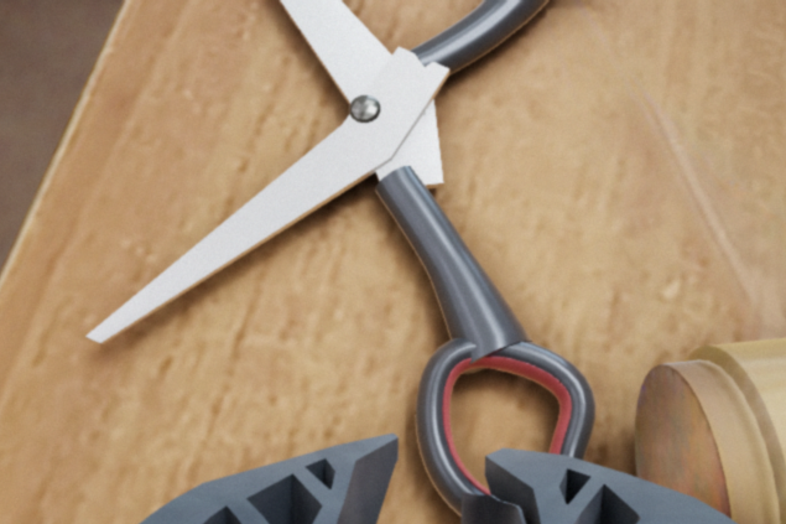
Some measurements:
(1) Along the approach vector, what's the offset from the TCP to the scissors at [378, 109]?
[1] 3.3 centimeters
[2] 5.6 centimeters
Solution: 2
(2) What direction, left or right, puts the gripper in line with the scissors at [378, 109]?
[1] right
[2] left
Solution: 2
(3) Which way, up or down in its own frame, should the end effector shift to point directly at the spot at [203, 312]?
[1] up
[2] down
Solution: 1
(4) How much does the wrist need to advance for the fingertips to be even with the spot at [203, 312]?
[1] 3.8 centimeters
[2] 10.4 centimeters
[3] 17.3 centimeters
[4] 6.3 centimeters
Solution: 1
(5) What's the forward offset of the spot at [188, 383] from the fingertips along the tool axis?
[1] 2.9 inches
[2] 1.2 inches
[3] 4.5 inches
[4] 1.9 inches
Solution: 2
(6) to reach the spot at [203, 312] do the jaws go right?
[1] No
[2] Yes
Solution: 1
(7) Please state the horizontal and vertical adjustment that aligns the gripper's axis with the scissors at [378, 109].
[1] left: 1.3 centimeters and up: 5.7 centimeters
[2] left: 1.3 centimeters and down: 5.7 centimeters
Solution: 1
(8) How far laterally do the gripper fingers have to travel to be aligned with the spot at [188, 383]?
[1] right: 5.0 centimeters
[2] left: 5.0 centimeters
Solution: 2
